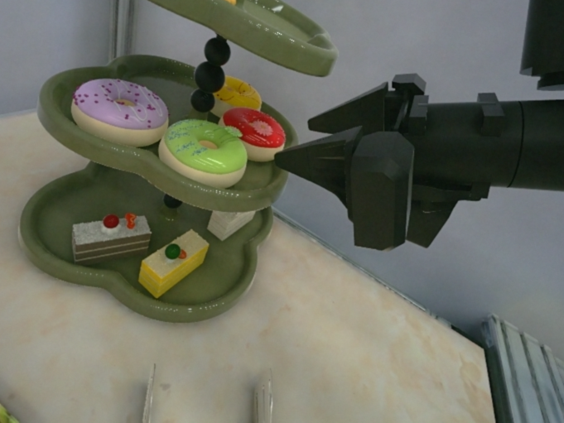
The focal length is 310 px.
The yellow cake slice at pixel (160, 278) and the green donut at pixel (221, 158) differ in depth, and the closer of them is the green donut.
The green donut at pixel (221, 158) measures 6.6 cm across.
